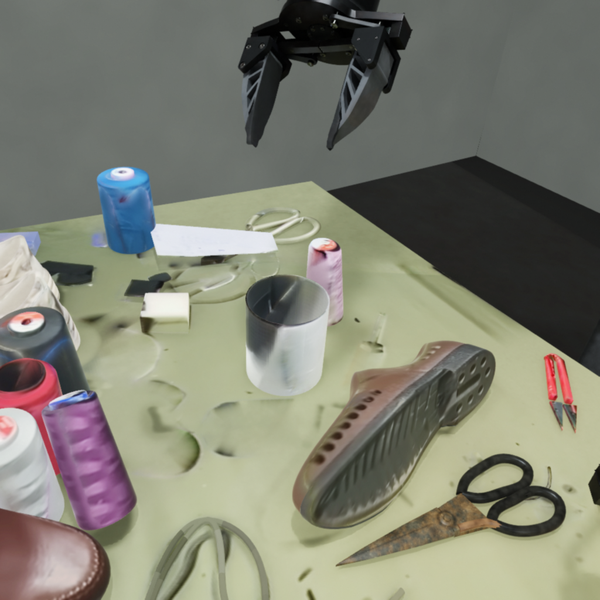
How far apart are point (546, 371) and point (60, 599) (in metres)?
0.520

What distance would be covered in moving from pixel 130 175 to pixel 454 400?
1.648ft

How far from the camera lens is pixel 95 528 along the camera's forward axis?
402mm

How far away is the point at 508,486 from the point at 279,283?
294 mm

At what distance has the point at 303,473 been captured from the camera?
1.362ft

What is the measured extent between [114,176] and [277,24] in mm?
348

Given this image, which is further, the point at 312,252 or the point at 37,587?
the point at 312,252

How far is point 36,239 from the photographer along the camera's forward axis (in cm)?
74.6

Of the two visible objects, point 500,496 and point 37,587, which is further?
point 500,496

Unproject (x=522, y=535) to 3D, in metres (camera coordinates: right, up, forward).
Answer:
(0.184, -0.195, 0.435)

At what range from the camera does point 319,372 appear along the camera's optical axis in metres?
0.563

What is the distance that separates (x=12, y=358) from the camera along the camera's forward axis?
0.442m

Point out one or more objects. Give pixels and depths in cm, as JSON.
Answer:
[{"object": "round open container", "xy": [288, 326], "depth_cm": 49.5}, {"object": "brown shoe", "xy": [415, 391], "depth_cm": 45.5}, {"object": "large scissors", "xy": [449, 517], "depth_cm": 44.0}, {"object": "shoelace", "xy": [157, 587], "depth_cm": 38.8}, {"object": "purple thread cone", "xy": [88, 443], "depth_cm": 39.7}]

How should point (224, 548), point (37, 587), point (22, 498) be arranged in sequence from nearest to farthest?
point (37, 587)
point (22, 498)
point (224, 548)

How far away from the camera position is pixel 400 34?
398 mm

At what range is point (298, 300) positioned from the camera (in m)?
0.578

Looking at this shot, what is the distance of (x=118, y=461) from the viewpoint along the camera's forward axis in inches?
16.40

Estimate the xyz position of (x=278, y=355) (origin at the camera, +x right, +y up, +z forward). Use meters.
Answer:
(-0.022, -0.055, 0.518)
